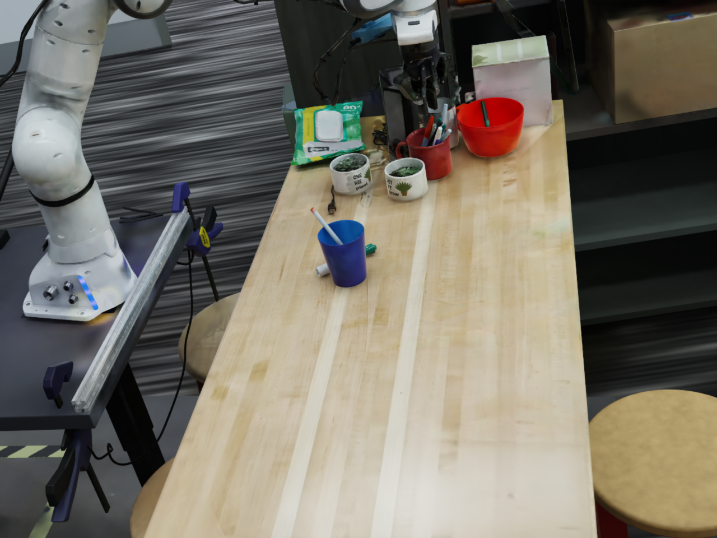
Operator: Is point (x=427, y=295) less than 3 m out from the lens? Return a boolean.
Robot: true
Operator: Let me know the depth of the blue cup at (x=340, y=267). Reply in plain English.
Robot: The estimated depth of the blue cup at (x=340, y=267) from the camera is 1.64 m.
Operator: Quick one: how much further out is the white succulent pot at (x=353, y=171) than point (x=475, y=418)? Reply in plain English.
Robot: Measured from the camera, the white succulent pot at (x=353, y=171) sits behind point (x=475, y=418) by 0.55 m.
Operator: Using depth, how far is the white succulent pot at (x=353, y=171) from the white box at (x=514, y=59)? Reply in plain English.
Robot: The 3D distance between the white succulent pot at (x=353, y=171) and the white box at (x=514, y=59) comes to 0.42 m.
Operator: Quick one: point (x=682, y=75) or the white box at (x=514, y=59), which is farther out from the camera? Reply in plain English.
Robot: Of the pair the white box at (x=514, y=59) and point (x=682, y=75), the one farther out is point (x=682, y=75).
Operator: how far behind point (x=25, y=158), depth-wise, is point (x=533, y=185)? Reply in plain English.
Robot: From the camera, point (x=533, y=185) is more distant than point (x=25, y=158) by 0.30 m.
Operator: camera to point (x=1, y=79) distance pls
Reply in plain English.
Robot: Point (x=1, y=79) is at a depth of 1.61 m.
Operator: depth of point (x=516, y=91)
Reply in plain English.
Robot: The scene depth at point (x=516, y=91) is 2.01 m.
